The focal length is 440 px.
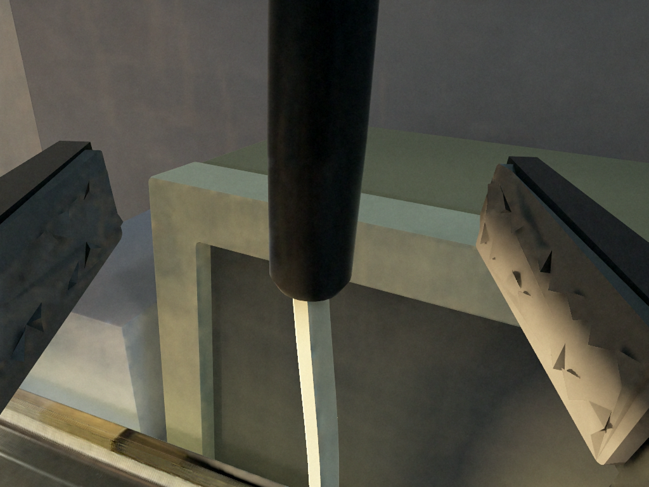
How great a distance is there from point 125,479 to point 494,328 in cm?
25.7

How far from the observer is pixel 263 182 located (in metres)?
0.277

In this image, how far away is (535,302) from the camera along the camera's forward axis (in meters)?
0.053

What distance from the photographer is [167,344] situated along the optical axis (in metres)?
0.320

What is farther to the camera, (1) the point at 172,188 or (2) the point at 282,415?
(2) the point at 282,415

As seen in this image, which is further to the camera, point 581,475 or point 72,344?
point 72,344

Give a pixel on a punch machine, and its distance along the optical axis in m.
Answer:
(335,78), 0.091 m

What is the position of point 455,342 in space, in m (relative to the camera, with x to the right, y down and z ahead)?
(0.073, 0.055, 0.244)

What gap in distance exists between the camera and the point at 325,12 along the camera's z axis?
85 mm

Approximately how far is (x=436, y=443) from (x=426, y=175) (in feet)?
0.575

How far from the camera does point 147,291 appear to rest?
0.375 meters

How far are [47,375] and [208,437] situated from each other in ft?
0.547

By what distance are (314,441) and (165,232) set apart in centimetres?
19.0

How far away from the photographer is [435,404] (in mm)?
261

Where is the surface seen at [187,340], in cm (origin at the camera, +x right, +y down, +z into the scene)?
(-9.7, 6.9, 31.0)

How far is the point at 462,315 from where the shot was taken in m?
0.237

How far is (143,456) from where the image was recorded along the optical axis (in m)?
0.290

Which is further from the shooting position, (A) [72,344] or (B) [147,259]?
(B) [147,259]
